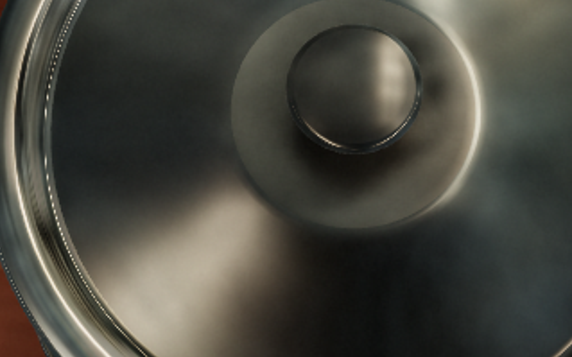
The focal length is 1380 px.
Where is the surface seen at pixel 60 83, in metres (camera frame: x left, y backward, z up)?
(0.030, -0.181, 0.012)

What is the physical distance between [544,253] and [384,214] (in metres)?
0.021

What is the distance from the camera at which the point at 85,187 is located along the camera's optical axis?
0.177 metres

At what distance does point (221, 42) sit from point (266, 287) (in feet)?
0.107

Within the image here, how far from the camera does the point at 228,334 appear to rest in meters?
0.171

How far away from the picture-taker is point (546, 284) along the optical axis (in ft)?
0.562

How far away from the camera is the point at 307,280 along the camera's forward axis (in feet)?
0.560

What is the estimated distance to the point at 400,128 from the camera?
16.5 centimetres

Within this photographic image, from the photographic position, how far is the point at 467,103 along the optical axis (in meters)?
0.175

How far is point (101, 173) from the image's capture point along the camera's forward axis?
0.177 meters

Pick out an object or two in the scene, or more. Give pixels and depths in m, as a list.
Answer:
- silver pot lid (515, 122): 0.175 m

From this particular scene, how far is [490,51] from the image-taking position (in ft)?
0.583

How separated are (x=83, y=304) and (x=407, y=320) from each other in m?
0.040

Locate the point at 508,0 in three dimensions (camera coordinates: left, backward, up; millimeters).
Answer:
(-29, -181, 23)
